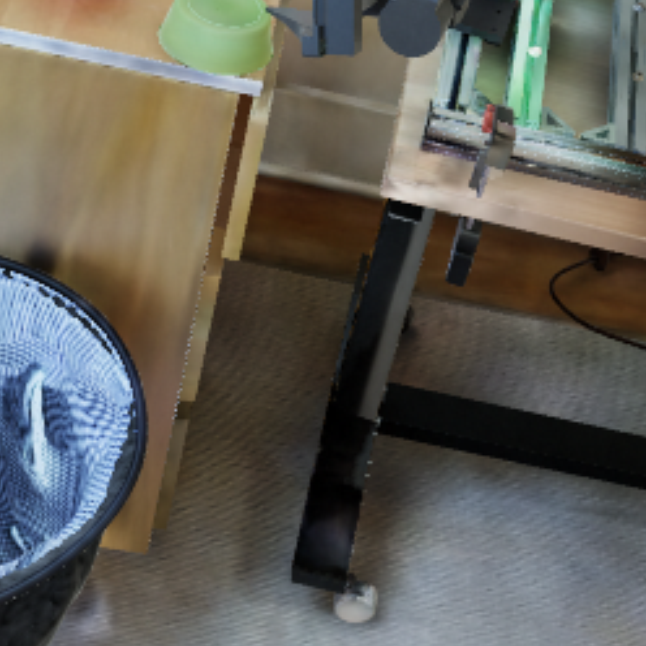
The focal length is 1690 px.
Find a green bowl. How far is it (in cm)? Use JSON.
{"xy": [238, 16], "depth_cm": 173.1}
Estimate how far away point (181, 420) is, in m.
2.029
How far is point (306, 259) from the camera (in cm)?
271.2
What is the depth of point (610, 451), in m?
2.367
